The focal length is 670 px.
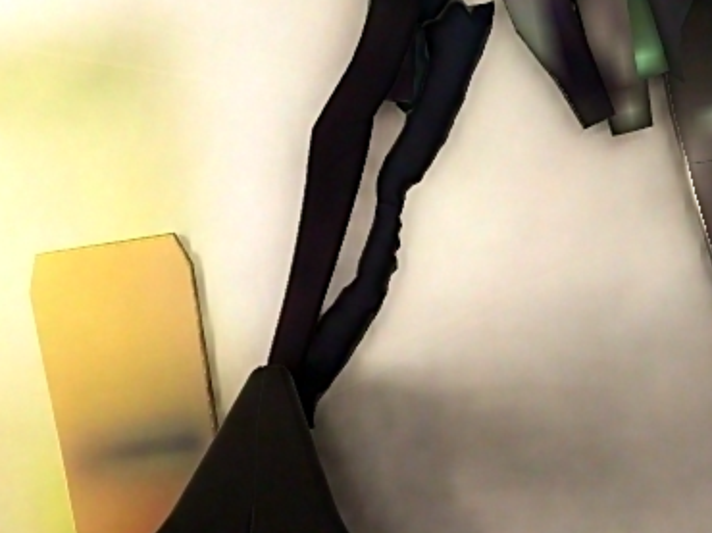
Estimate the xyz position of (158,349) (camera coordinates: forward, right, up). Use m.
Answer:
(0.095, -0.028, -0.012)

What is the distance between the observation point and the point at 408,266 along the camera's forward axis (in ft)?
0.313

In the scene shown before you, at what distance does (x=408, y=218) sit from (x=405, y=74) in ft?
0.065

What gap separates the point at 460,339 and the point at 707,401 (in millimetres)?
35

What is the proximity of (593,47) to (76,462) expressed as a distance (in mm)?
93

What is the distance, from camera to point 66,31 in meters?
0.090

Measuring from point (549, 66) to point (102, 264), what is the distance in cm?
6.7

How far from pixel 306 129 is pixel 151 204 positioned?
0.081 ft

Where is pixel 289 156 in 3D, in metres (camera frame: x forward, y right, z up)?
(0.093, -0.010, 0.016)

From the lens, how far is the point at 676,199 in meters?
0.095

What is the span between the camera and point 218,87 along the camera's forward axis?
0.300 ft

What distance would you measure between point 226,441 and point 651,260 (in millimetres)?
63

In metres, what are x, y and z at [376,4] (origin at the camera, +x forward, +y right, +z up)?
(0.085, 0.002, 0.034)

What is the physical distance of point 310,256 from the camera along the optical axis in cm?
9.0

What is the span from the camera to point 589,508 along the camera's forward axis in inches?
3.97

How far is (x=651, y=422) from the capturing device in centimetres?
9.9

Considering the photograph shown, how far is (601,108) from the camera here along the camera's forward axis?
90 millimetres

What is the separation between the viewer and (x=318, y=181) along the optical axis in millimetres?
88
